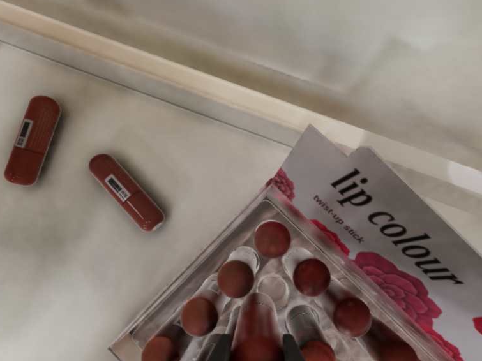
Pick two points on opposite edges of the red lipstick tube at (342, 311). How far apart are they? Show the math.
Actual span ~ 2.1 cm
Endpoints: (333, 323), (356, 295)
Apparent span = sqrt((356 - 333)**2 + (323 - 295)**2) = 36 px
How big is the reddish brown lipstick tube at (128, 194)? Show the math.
Actual span ~ 7.8 cm
Endpoints: (94, 156), (158, 227)
Apparent span = sqrt((158 - 94)**2 + (227 - 156)**2) = 96 px
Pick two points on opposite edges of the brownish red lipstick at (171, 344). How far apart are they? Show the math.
Actual span ~ 2.1 cm
Endpoints: (157, 331), (183, 355)
Apparent span = sqrt((183 - 157)**2 + (355 - 331)**2) = 35 px
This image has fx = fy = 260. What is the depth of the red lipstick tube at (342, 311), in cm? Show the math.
Distance from the camera = focal length * actual span / apparent span = 260 * 2.1 / 36 = 15.2 cm
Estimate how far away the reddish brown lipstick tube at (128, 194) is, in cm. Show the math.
Distance from the camera = focal length * actual span / apparent span = 260 * 7.8 / 96 = 21.1 cm
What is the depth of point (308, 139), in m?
0.102
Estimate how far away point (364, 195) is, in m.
0.101
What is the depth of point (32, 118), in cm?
21.6
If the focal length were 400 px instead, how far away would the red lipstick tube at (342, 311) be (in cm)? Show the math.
Distance from the camera = focal length * actual span / apparent span = 400 * 2.1 / 36 = 23.3 cm
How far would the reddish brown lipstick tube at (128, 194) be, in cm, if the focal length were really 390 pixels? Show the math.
Distance from the camera = focal length * actual span / apparent span = 390 * 7.8 / 96 = 31.7 cm
